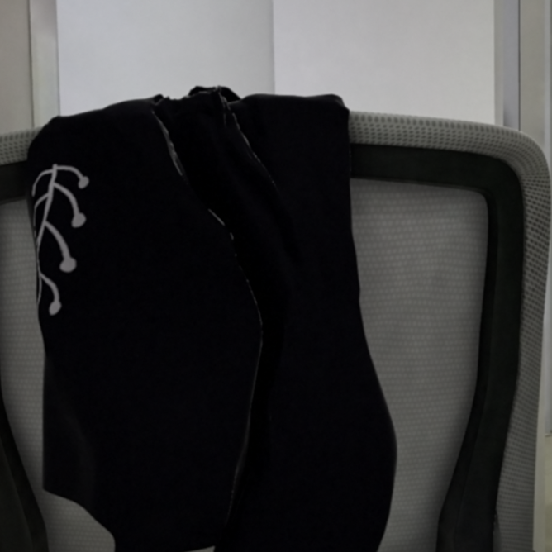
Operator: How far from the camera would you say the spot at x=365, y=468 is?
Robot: 18.2 inches.
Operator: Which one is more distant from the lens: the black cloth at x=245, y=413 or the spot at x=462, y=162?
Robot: The spot at x=462, y=162.
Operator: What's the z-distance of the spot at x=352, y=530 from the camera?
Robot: 17.9 inches.
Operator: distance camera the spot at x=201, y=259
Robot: 17.4 inches.
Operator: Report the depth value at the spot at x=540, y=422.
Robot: 76.4 inches.
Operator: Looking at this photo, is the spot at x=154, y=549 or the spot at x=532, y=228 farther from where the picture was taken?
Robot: The spot at x=532, y=228.
